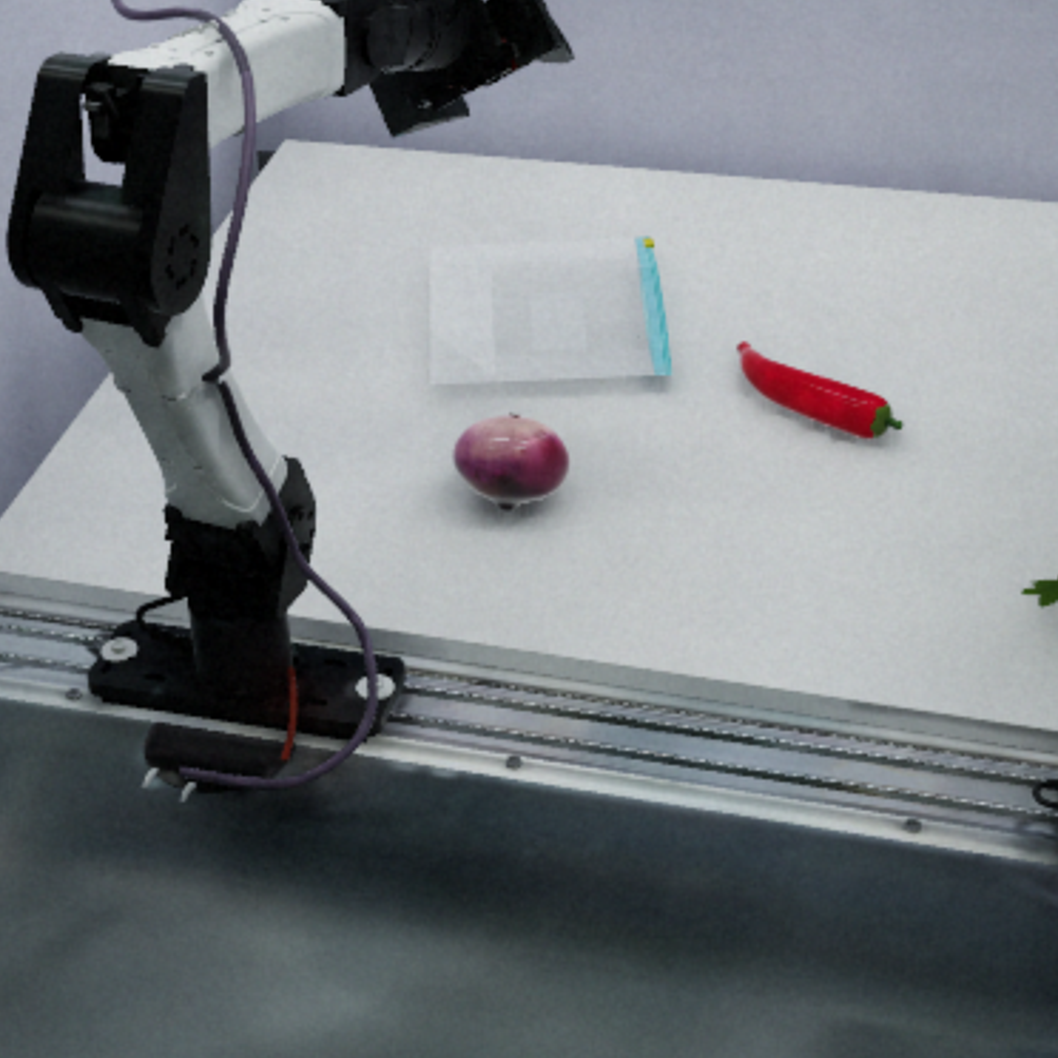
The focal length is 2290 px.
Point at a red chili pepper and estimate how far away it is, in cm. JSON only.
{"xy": [766, 373], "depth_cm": 172.0}
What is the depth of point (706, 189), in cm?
202.7
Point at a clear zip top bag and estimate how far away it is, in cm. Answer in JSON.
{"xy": [499, 308], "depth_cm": 182.2}
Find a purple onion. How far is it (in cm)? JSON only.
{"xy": [479, 456], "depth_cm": 159.9}
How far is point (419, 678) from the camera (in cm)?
149.4
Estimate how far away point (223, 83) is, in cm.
124.3
